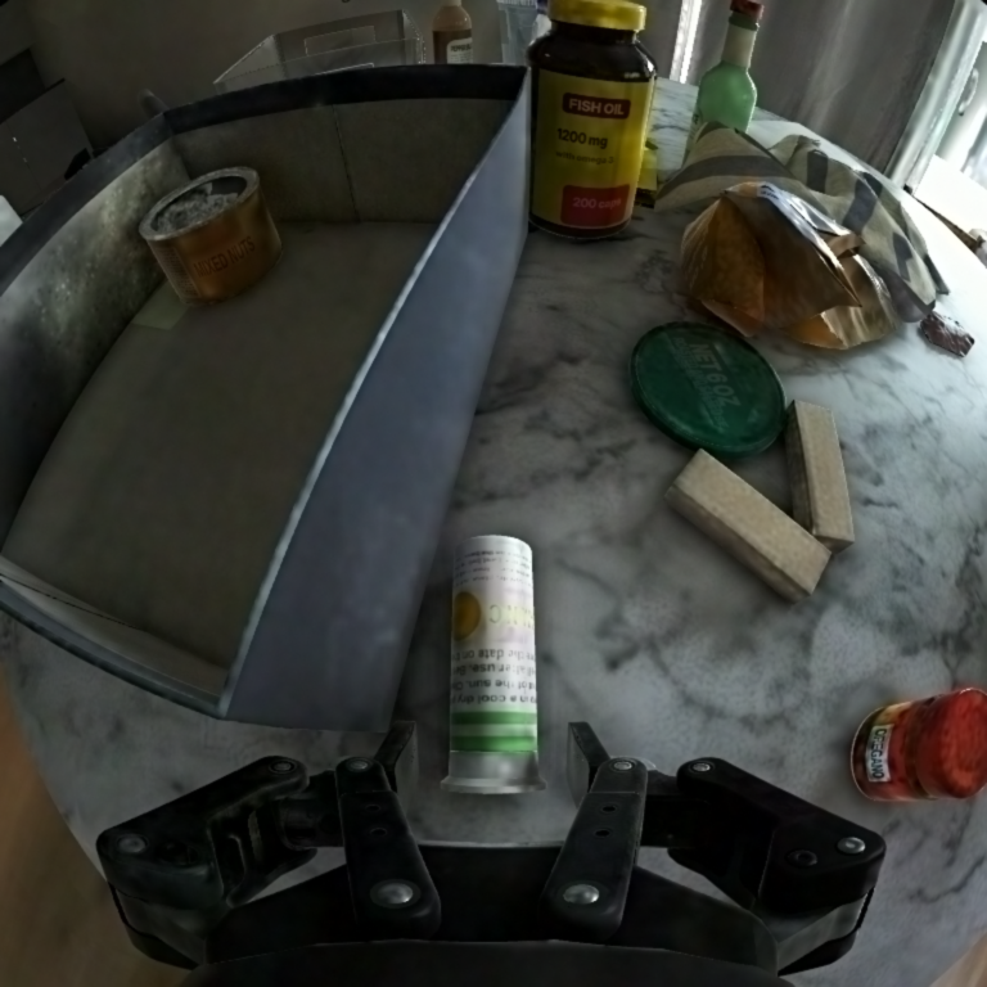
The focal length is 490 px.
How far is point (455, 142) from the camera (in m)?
0.246
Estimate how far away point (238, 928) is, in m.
0.043
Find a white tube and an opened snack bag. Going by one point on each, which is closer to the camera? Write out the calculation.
White tube: pixel (496, 566), depth ~ 16.3 cm
Opened snack bag: pixel (776, 280), depth ~ 22.7 cm
Compare the depths: 16.3 < 22.7
Closer to the camera: white tube
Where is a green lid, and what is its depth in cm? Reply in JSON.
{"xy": [686, 379], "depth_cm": 23.1}
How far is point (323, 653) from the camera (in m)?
0.095
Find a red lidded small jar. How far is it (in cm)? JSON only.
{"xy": [882, 757], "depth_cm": 13.0}
